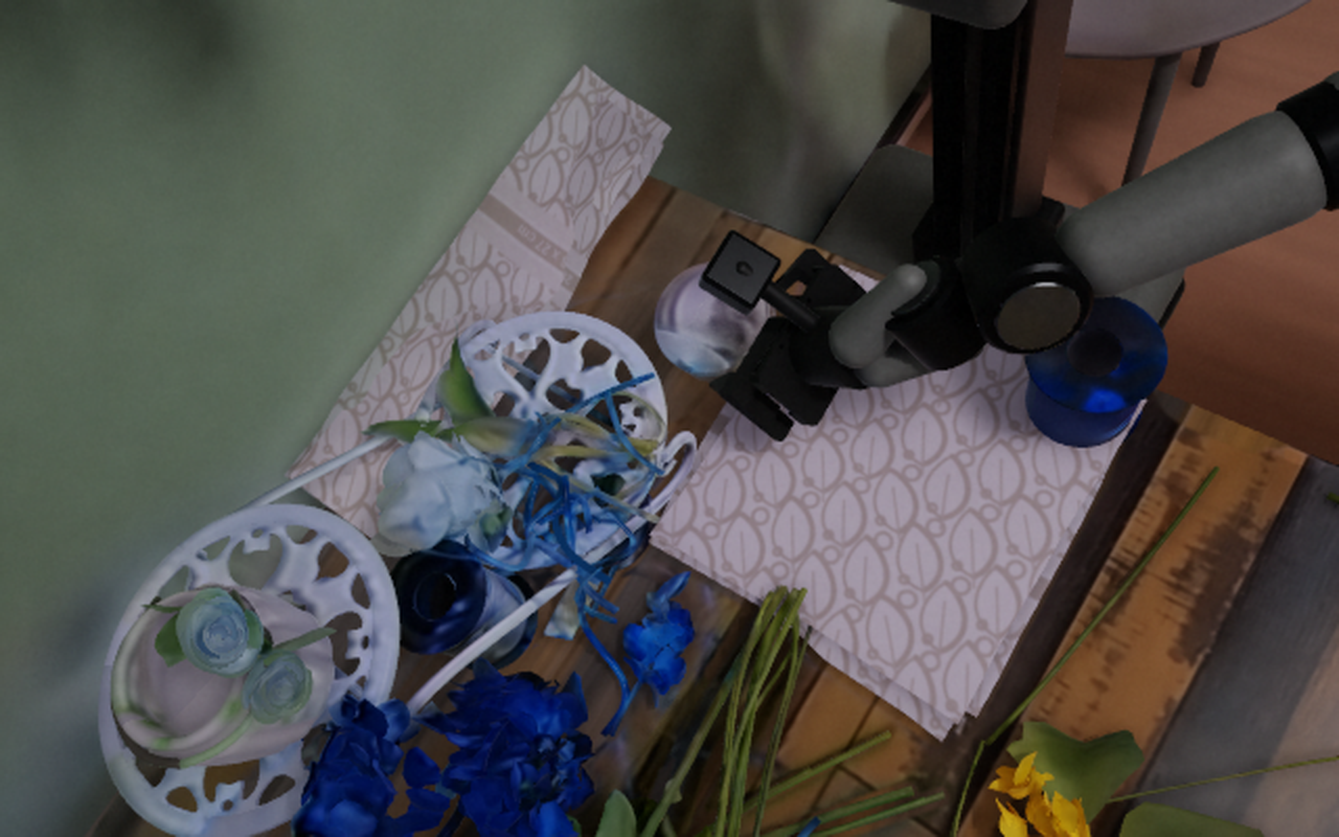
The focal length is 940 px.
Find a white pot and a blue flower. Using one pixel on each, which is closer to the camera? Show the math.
White pot: pixel (233, 655), depth ≈ 49.0 cm
Blue flower: pixel (637, 639), depth ≈ 72.5 cm
Comparison: 49.0 < 72.5
Closer: white pot
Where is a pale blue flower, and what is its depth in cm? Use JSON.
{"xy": [415, 501], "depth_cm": 68.5}
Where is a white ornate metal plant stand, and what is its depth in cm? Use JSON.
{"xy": [331, 528], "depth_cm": 64.5}
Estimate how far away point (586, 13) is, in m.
0.871
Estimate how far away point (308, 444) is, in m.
0.828
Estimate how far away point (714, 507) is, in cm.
75.4
